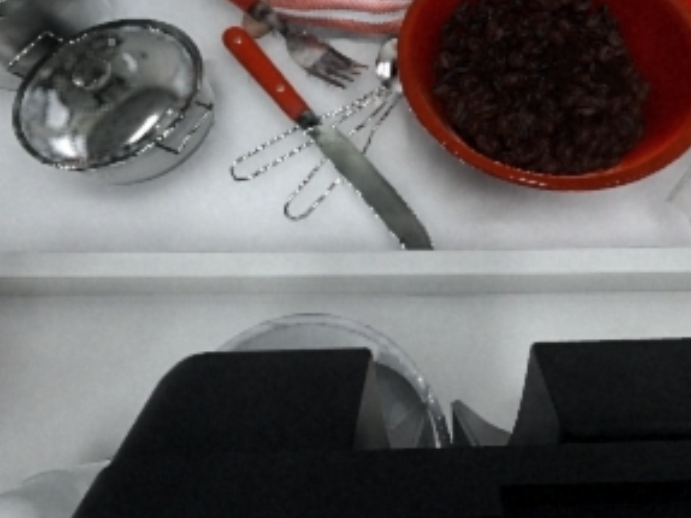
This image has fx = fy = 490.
- Is pixel <145, 61> more remote from the camera than pixel <340, 321>?
- yes
- Say the depth of pixel <533, 191>. A rough figure will do.
- I'd estimate 26 centimetres.
- Next, the distance between pixel <157, 68> and pixel <294, 208>. A rough figure will do.
- Close to 10 centimetres.
- need distance pixel <145, 61> to pixel <533, 191>
A rough figure will do.
- Somewhere around 22 centimetres.
- What's the range from the camera to pixel <689, 75>? A rough figure will do.
- The camera is 21 centimetres from pixel <689, 75>.
- What's the as-the-crow-flies distance from pixel <689, 75> to pixel <340, 321>? A rough figure will do.
- The distance is about 21 centimetres.
